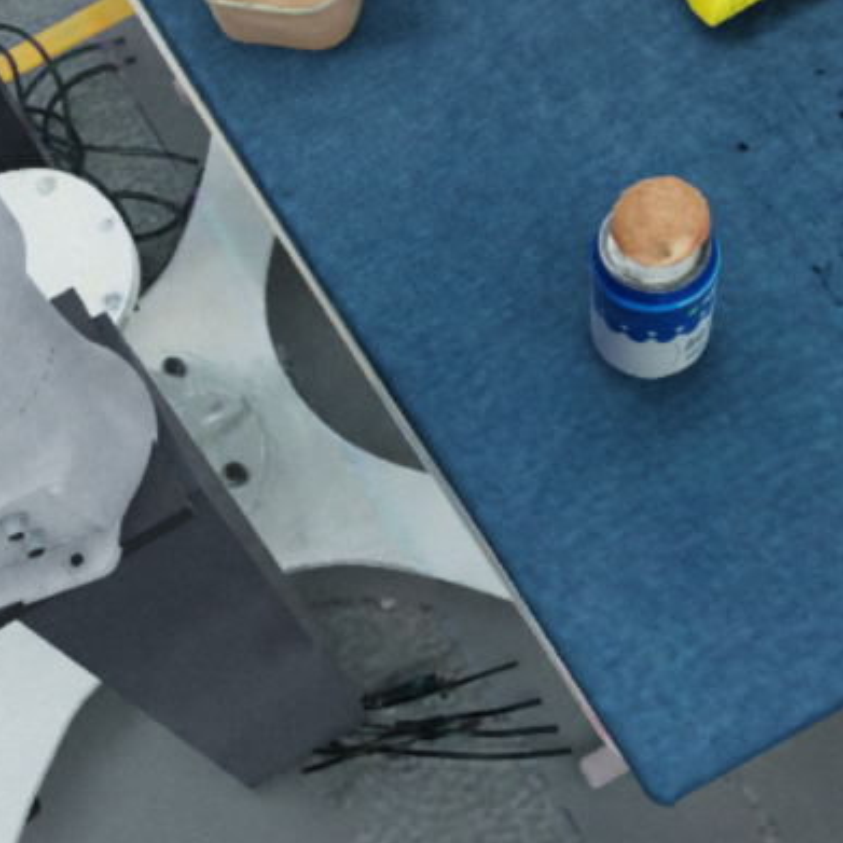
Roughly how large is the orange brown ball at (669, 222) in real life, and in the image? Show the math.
True size ~ 4.8 cm
Opposite edges: (610, 222), (708, 222)
Size in pixels = 708 - 610 = 98 px
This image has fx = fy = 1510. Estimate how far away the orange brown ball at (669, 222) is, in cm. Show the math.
Depth = focal length * true size / size in pixels = 1510 * 4.8 / 98 = 74.0 cm
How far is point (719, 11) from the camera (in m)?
0.922
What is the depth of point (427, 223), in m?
0.939
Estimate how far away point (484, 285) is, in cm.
91.3
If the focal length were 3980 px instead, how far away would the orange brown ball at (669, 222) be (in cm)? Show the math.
Depth = focal length * true size / size in pixels = 3980 * 4.8 / 98 = 194.9 cm
